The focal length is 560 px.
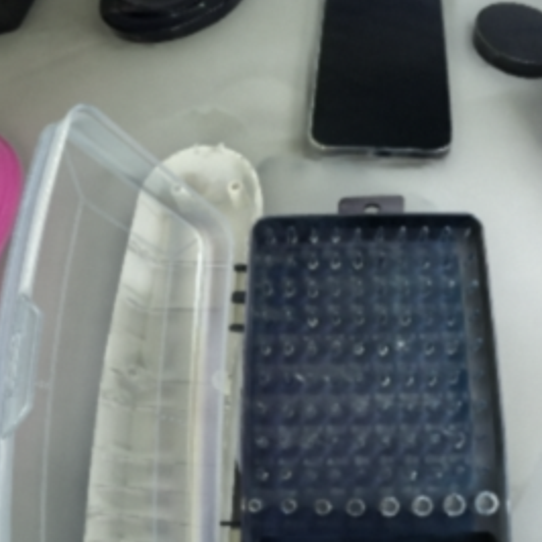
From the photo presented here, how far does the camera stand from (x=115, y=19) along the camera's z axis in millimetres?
332

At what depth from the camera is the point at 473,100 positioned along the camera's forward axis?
11.08 inches

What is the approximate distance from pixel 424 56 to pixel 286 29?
0.282 feet

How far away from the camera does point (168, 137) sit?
29.7cm

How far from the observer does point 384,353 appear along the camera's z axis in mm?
193

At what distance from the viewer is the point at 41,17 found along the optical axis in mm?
367

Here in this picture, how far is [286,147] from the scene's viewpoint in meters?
0.283

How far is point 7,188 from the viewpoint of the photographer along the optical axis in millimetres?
290

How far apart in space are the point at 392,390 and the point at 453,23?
0.237m

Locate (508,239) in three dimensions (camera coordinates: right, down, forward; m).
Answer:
(0.109, -0.016, 0.246)

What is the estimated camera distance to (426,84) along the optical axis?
0.913 ft

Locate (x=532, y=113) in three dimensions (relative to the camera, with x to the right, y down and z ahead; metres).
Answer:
(0.138, -0.089, 0.274)
